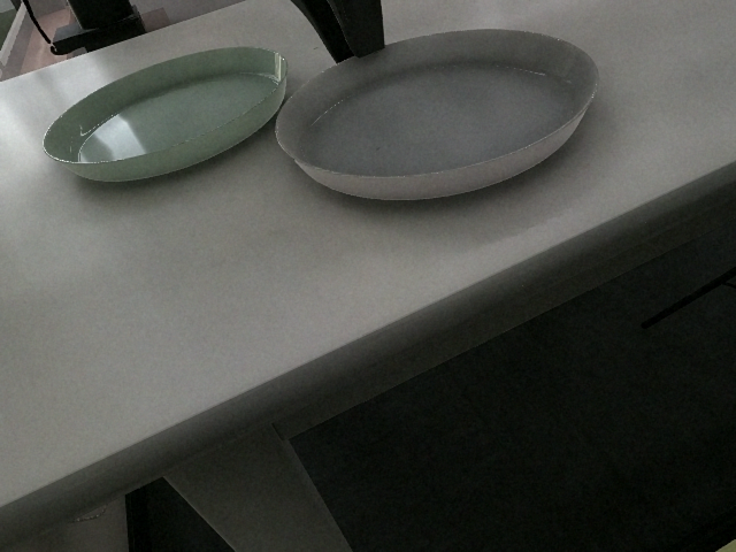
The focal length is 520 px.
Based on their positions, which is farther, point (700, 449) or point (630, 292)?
point (630, 292)

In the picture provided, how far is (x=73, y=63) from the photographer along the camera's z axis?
0.60 meters

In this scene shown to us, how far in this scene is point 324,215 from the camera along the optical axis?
0.892 ft

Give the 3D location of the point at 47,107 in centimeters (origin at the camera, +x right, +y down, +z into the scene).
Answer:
(-30.8, -16.2, 50.1)

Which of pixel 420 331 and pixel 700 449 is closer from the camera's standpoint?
pixel 420 331

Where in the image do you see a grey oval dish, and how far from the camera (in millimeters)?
[415, 147], 296 millimeters

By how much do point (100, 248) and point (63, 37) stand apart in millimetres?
538

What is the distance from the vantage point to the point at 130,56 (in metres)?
0.57

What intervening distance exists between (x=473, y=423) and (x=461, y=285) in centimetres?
82.9

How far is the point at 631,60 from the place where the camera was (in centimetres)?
33.0

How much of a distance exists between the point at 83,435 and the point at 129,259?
0.11 m

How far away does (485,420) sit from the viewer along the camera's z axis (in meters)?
0.98

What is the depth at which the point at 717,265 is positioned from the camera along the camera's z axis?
1142mm

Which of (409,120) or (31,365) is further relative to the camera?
(409,120)

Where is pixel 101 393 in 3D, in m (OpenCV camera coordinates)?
(-0.107, 0.048, 0.210)

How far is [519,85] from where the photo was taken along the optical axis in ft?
1.07

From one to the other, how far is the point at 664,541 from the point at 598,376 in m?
0.30

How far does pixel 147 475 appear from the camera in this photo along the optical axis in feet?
0.66

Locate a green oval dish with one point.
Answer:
(94, 129)
